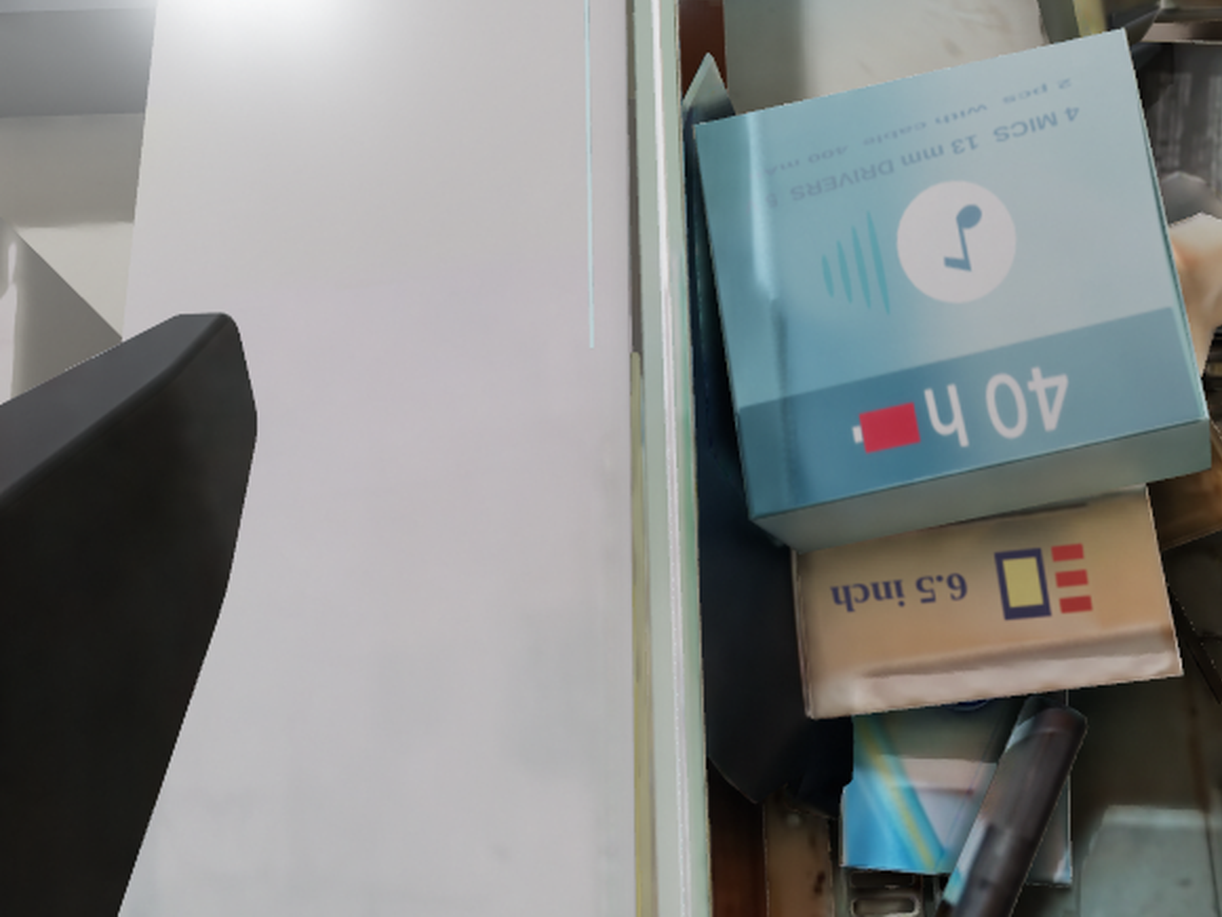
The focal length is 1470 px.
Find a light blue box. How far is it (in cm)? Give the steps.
Location: (1035, 270)
Opposite edges: (725, 343), (1173, 247)
Size in pixels = sqrt((1173 - 725)**2 + (343 - 247)**2) = 458 px
True size ~ 9.8 cm
Distance from the camera = focal length * true size / size in pixels = 1470 * 9.8 / 458 = 31.5 cm
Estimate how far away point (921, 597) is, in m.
0.347
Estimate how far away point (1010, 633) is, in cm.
34.0
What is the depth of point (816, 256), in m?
0.330
